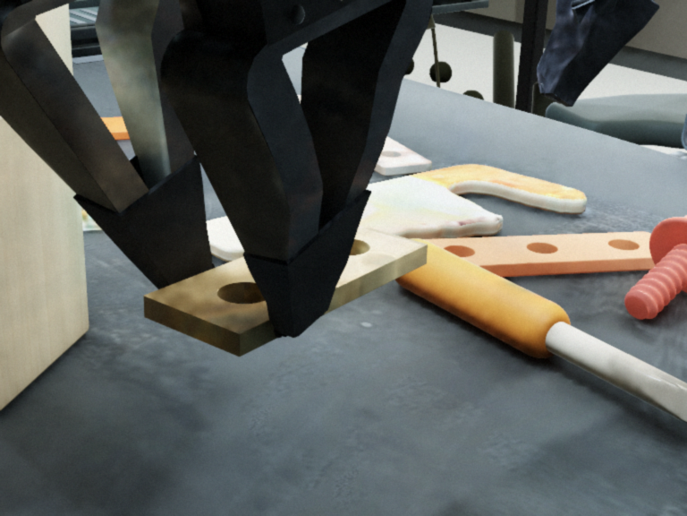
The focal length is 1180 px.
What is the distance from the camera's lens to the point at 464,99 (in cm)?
73.9

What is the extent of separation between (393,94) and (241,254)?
0.820 feet

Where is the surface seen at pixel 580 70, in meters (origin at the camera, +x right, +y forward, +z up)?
(0.057, 0.284, 0.045)

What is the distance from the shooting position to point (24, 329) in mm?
363

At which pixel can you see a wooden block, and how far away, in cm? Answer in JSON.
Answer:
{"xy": [233, 300], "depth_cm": 27.2}

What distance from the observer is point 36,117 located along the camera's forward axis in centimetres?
24.2

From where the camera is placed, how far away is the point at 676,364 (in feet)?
1.32

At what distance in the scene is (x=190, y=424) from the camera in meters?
0.35

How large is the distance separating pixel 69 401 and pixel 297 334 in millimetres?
137

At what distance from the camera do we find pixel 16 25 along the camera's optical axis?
22.9 cm

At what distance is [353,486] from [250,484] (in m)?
0.03

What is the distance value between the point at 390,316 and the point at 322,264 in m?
0.19

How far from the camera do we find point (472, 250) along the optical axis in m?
0.48

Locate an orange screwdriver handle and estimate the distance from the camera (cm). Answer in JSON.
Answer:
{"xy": [520, 322], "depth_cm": 39.6}

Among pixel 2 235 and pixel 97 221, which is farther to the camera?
pixel 2 235

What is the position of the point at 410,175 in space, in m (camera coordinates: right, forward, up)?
(0.034, 0.591, 0.042)

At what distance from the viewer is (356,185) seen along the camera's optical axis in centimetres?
23.6

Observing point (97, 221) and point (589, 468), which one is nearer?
point (97, 221)

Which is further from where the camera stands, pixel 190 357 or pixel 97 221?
pixel 190 357

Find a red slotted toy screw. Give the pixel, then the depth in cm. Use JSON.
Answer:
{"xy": [665, 233], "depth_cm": 45.2}
